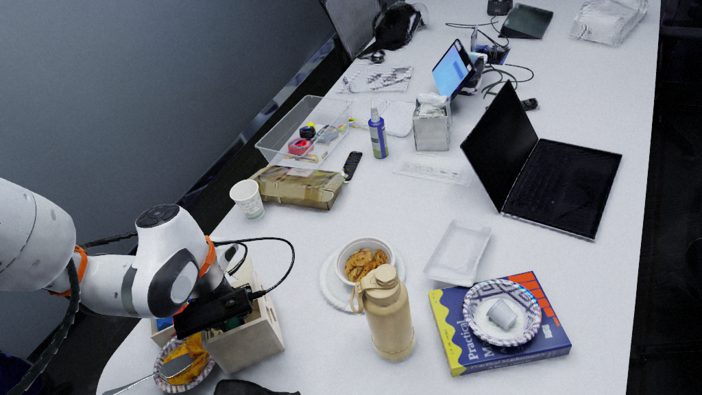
1. Depth reading at the cardboard box at (306, 182) in m?
1.28 meters
2. Depth to the laptop at (500, 142), please. (in m)
1.18 meters
3. Give me the depth of the steel cake server at (175, 369). (in m)
0.96 meters
4. The point at (418, 129) or the point at (668, 260), farther from camera?
the point at (668, 260)
5. Say whether the tablet at (466, 81) is located less than 0.7 meters from the camera that shot this. (yes/no)
no
6. Tell me if the point at (500, 254) is nearer to the camera than 0.4 meters. (yes/no)
no
